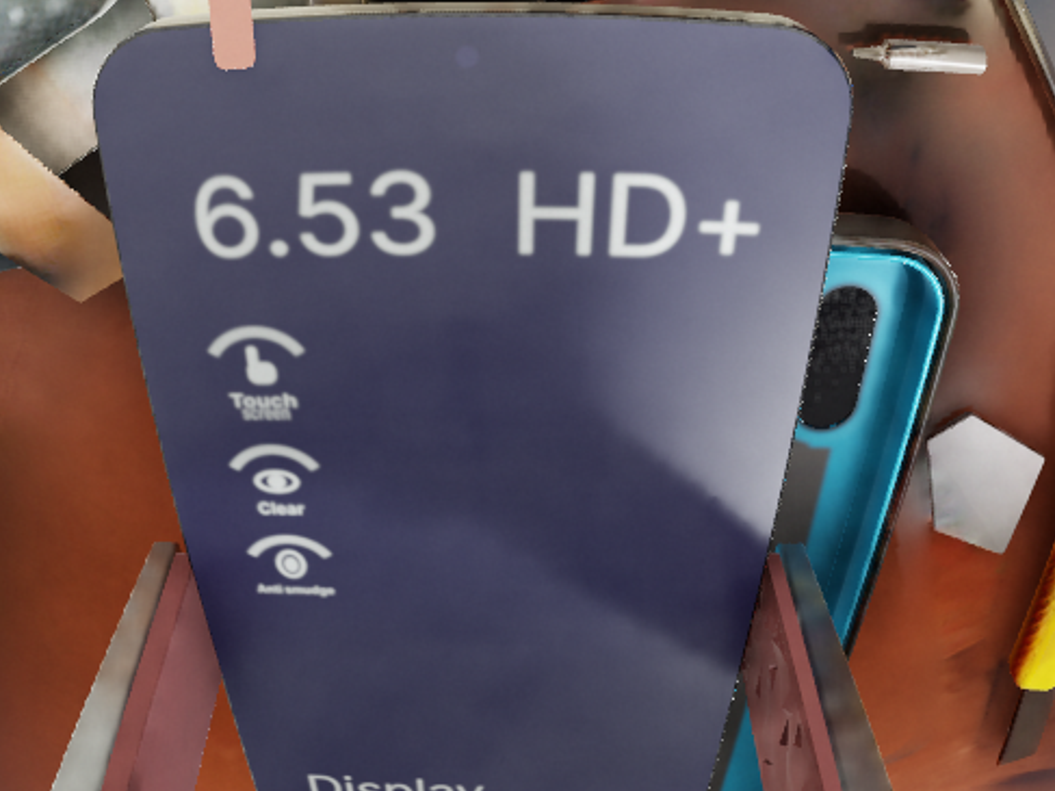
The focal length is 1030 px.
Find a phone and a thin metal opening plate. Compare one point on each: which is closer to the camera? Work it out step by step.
Phone: pixel (427, 605), depth ≈ 13.3 cm
Thin metal opening plate: pixel (1001, 473), depth ≈ 16.8 cm
Compare the depths: 13.3 < 16.8
Answer: phone
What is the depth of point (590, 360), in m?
0.109
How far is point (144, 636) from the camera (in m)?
0.119
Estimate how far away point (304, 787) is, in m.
0.160
